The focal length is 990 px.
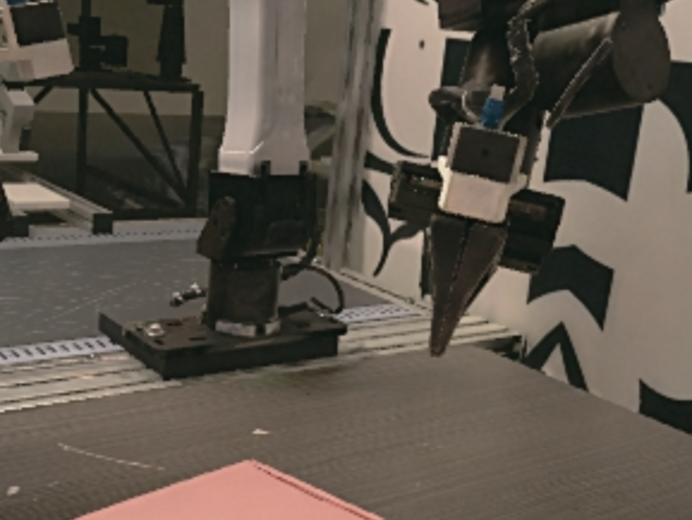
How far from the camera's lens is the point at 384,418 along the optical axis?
2.554 feet

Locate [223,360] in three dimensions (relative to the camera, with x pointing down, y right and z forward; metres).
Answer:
(0.086, -0.105, 0.843)

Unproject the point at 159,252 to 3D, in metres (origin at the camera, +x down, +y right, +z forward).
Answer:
(-0.009, -0.233, 1.226)

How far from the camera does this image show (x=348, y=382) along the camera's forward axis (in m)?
0.851

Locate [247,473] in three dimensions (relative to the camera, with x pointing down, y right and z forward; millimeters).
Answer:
(122, -56, 563)

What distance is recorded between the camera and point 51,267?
3.633ft

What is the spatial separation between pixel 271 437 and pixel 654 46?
36.8cm

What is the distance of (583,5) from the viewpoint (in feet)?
1.883

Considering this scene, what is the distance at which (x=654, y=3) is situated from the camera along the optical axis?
579mm

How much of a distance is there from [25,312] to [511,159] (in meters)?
0.589

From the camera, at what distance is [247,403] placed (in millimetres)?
777

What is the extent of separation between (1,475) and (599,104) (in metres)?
0.427

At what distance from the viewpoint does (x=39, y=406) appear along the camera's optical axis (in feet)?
2.390

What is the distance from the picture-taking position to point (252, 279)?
84.0cm

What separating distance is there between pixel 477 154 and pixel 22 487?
1.122 feet

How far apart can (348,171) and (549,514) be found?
64.3 centimetres

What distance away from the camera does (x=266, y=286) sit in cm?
84.9
